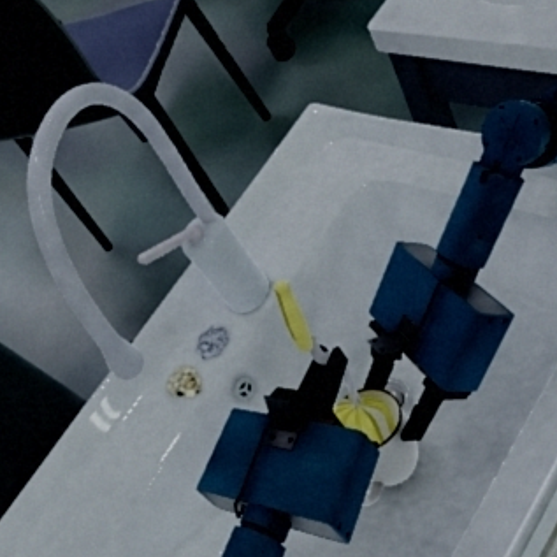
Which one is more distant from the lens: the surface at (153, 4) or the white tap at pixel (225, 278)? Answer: The surface at (153, 4).
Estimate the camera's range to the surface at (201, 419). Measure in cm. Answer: 81.3 cm.
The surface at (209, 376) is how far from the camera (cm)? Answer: 83.2 cm.
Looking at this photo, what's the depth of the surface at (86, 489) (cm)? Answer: 79.8 cm.
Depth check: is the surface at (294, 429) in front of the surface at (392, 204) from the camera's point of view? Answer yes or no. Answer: Yes.
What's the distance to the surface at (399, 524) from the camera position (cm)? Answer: 80.2 cm.
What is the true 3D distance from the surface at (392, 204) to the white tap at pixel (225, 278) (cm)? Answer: 23.7 cm.
